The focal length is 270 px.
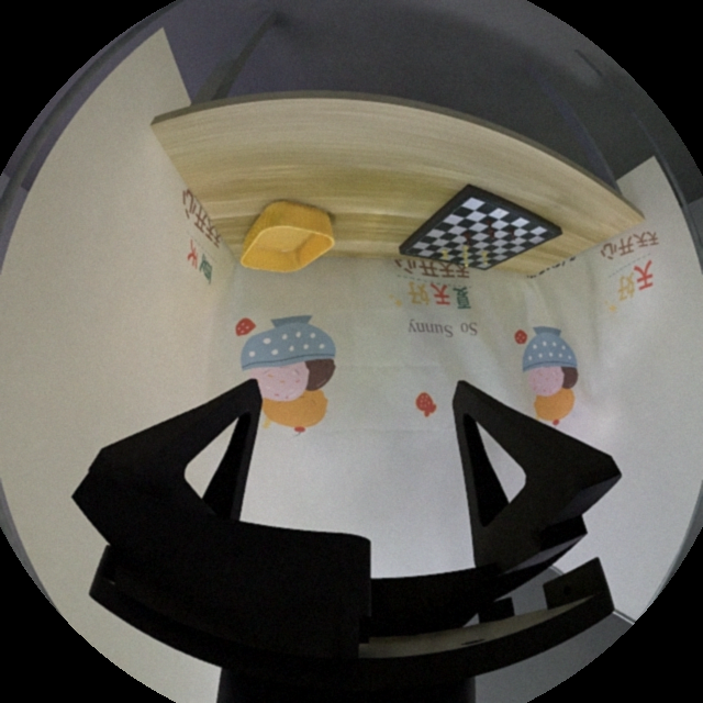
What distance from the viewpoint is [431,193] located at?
45.8 centimetres

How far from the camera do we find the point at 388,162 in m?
0.373

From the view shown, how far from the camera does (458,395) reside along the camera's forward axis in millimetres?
111

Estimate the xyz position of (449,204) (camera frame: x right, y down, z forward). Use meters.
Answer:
(0.201, -0.300, 0.473)

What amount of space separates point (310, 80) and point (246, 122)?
811 mm

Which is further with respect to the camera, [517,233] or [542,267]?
[542,267]

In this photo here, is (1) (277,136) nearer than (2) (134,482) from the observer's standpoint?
No

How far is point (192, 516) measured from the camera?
3.7 centimetres

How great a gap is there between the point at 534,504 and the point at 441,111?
436 millimetres

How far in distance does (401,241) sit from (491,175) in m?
0.325

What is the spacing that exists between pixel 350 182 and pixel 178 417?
494 mm

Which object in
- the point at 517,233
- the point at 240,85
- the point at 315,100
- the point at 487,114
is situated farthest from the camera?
the point at 487,114

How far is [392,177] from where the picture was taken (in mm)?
415

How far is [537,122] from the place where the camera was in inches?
27.69

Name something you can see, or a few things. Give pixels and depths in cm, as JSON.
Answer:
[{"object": "yellow plastic container", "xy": [274, 236], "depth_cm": 62.3}]

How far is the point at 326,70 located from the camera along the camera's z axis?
61.0cm

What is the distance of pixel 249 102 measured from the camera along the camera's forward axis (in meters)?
0.229

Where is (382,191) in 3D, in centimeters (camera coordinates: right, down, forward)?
(6.1, -31.0, 46.0)
